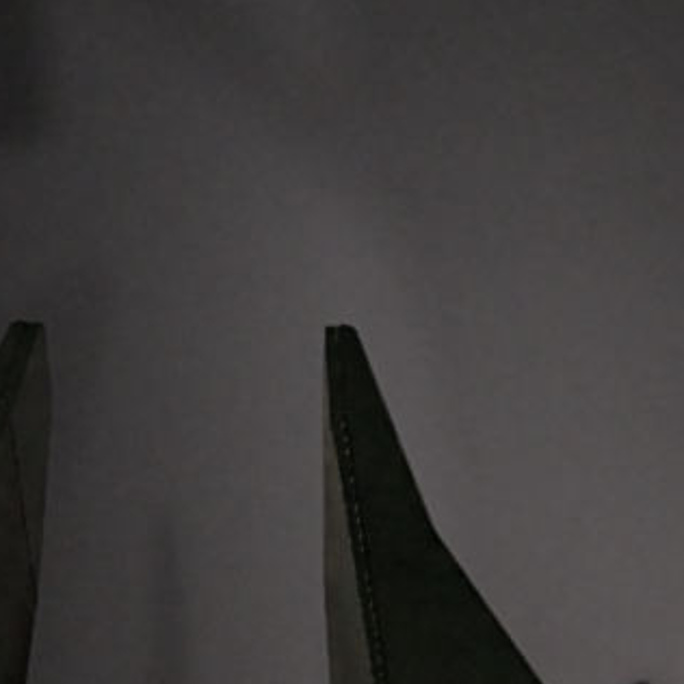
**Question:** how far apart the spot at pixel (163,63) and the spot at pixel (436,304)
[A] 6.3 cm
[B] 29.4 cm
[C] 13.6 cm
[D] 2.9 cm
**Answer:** A

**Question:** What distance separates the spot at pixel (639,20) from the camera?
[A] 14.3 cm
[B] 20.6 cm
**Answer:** A

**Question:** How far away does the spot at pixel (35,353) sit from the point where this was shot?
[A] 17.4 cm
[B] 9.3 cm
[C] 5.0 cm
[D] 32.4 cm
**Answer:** B

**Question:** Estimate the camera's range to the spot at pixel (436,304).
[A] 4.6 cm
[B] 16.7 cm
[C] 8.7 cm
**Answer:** B

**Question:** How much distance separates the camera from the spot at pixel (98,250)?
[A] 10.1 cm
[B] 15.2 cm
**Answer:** B

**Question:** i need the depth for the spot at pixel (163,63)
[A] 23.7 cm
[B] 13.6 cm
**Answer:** B

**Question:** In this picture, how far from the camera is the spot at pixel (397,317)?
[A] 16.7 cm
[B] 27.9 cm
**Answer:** A

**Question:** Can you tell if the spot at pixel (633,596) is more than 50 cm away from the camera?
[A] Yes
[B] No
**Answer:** B

